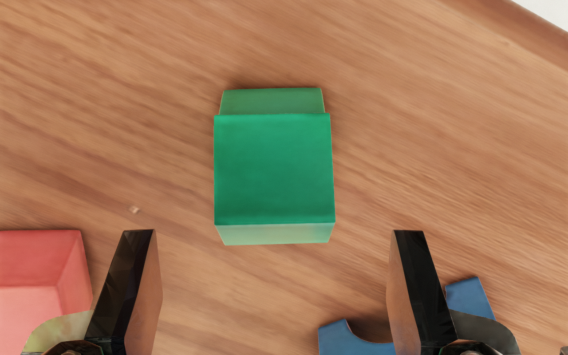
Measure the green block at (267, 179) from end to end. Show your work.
Physical size ≈ 2.9 cm
Endpoints: (213, 180), (333, 178)
Size in pixels = √((333 − 213)² + (180 − 178)²) = 120 px
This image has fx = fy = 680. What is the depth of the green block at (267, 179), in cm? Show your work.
Depth = focal length × physical size ÷ size in pixels = 680 × 2.9 ÷ 120 = 16.4 cm
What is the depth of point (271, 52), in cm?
19.5
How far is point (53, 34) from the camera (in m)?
0.191
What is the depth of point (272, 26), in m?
0.191
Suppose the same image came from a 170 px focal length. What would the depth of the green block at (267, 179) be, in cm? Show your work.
Depth = focal length × physical size ÷ size in pixels = 170 × 2.9 ÷ 120 = 4.1 cm
